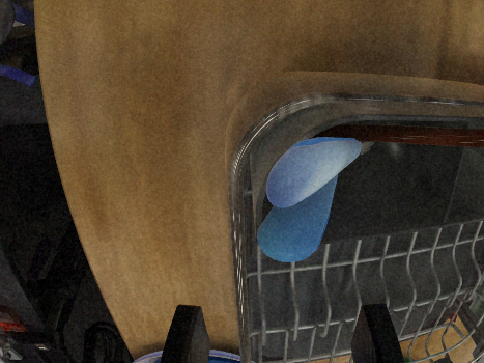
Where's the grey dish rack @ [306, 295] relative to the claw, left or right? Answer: right
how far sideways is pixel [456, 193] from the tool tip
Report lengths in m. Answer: 0.11 meters right
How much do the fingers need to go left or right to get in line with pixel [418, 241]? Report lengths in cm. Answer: 15 centimeters right
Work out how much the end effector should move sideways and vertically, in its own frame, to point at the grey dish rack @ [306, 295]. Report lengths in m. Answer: 0.03 meters right, 0.19 meters down
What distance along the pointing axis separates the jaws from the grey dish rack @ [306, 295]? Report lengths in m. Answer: 0.18 meters
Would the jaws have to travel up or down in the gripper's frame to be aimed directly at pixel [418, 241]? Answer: down
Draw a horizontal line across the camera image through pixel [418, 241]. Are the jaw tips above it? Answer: nope
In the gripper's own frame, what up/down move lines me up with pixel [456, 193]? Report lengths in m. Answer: 0.01 meters down
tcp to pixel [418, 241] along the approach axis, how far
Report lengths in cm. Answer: 19 centimeters
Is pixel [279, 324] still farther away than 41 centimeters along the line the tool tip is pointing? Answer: nope
